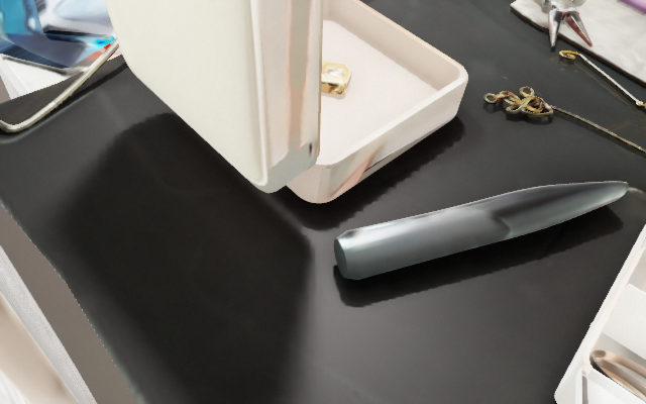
**How far back from the lens is the beige cord near (45, 109)? Use a full sentence.**
The camera sees the beige cord near (45, 109) at a depth of 0.250 m.

**From the camera's point of view, which is nearer: point (473, 401) or the tangled necklace near (525, 105)? Use a full sentence.**
Between the tangled necklace near (525, 105) and point (473, 401), the nearer to the camera turns out to be point (473, 401).

**How far away from the viewer does point (122, 320) sit? Tell me briefly.**
The distance between the lens and point (122, 320) is 0.193 m.

**what is distance of point (460, 116) to the camera
Tell me briefly.**
Point (460, 116) appears at a camera distance of 0.274 m.

**Can you tell me whether point (573, 389) or point (525, 95) is closer to the camera? Use a full sentence.**
In this photo, of point (573, 389) and point (525, 95), the one closer to the camera is point (573, 389).

